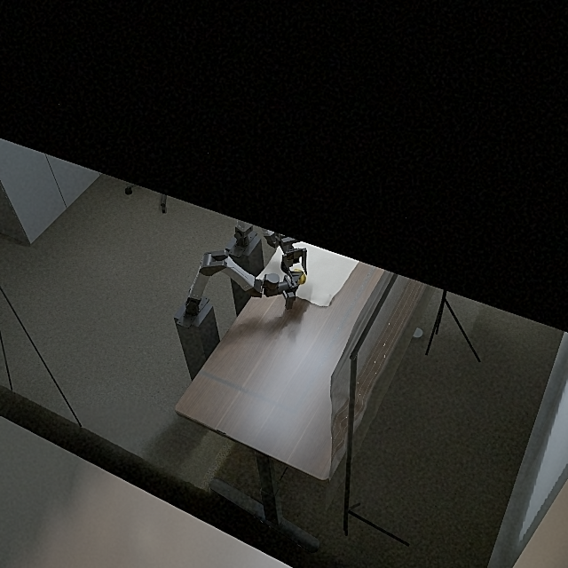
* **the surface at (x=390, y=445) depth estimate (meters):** 3.8
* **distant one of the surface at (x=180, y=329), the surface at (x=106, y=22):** surface at (x=180, y=329)
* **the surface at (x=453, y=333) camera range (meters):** 4.3
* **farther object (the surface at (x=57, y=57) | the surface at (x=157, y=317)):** surface at (x=157, y=317)
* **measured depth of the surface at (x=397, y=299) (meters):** 2.9
